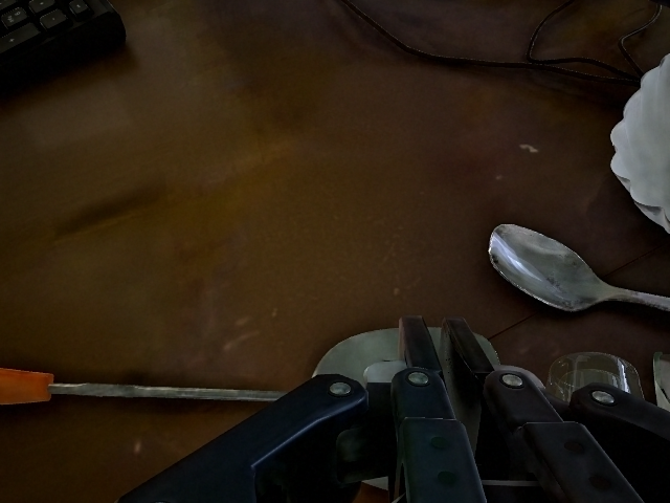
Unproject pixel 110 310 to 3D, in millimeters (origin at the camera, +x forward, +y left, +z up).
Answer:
(276, 114, -30)

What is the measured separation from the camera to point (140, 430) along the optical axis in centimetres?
24.8

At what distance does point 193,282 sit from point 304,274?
0.06 m

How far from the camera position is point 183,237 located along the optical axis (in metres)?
0.30

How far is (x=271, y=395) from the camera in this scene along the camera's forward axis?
0.25 m

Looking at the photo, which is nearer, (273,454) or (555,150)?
(273,454)

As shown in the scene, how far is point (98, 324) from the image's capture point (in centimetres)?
27.3

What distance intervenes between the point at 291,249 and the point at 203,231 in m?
0.05

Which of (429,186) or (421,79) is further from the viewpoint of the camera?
(421,79)

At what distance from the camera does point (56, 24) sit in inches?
13.62

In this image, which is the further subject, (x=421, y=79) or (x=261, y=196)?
(x=421, y=79)

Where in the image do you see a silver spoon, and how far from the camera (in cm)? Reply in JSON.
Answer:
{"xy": [535, 264], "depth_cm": 28.7}

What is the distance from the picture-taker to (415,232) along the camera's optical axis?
0.30 metres

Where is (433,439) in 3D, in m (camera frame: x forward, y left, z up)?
(0.096, -0.017, -0.033)

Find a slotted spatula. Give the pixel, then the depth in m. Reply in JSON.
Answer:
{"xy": [24, 389], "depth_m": 0.243}

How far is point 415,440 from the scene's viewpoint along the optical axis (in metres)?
0.10

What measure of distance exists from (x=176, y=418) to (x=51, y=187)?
158 mm

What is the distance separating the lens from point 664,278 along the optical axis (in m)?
0.29

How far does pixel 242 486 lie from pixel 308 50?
335 mm
